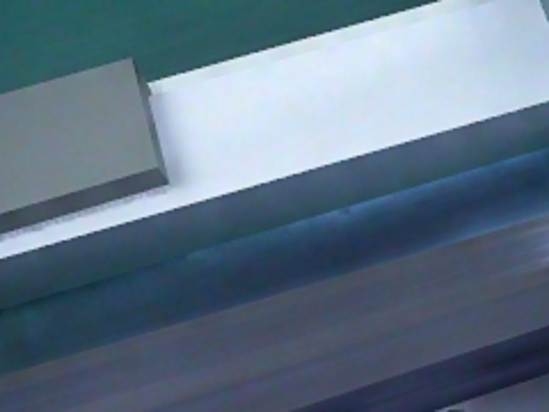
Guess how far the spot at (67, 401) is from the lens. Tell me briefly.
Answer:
I'd estimate 171 millimeters.
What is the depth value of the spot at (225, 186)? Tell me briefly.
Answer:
Depth: 176 millimeters.
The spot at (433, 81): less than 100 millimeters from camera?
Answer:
no
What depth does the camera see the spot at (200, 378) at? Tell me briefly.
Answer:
Close to 168 millimeters.
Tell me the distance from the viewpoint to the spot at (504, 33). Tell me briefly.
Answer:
That's 177 millimeters.
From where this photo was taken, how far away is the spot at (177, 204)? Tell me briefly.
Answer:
Approximately 176 millimeters.
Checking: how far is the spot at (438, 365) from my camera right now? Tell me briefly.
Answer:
Roughly 163 millimeters.
